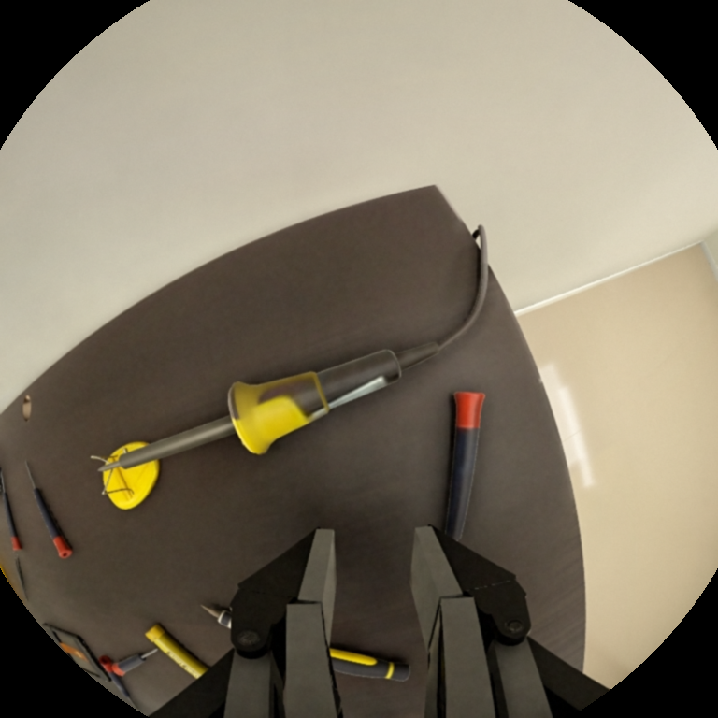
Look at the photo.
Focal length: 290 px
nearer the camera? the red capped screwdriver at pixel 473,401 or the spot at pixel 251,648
spot at pixel 251,648
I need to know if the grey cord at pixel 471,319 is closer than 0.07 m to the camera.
no
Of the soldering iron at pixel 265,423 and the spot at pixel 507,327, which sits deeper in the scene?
spot at pixel 507,327
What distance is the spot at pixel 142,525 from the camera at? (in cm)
13.5
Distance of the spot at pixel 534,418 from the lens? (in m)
0.143
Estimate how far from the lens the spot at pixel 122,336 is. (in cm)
16.5
